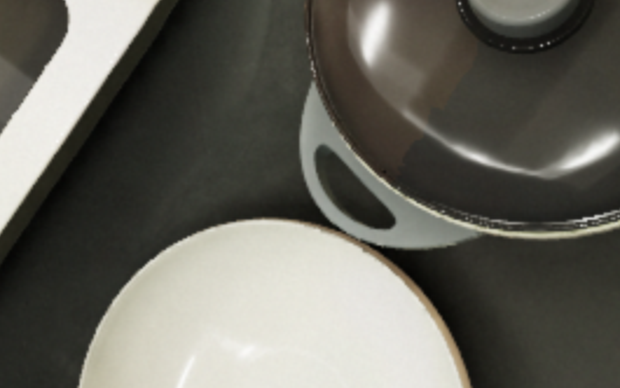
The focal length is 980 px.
Q1. How far from the camera would you say the white bowl near x=265, y=328 is?
A1. 31.5 centimeters.

Q2. In this picture, how far from the camera is the white pot near x=415, y=218?
A2. 26.1 centimeters.

Q3. How far into the scene is the spot at pixel x=17, y=251, counting from the camera?
A3. 34.7 centimeters.

Q4. Please report the distance between the lens and the spot at pixel x=263, y=54.
A4. 33.0 centimeters.

Q5. What's the distance from my viewpoint to the spot at pixel x=5, y=227?
A5. 31.4 centimeters.

Q6. Estimate the distance from the camera to the spot at pixel x=618, y=134.
A6. 23.1 centimeters.

Q7. Could you estimate how far the spot at pixel x=85, y=29 is from the camera?
A7. 31.1 centimeters.

Q8. camera to the spot at pixel x=167, y=85 distance pls
A8. 33.9 centimeters.

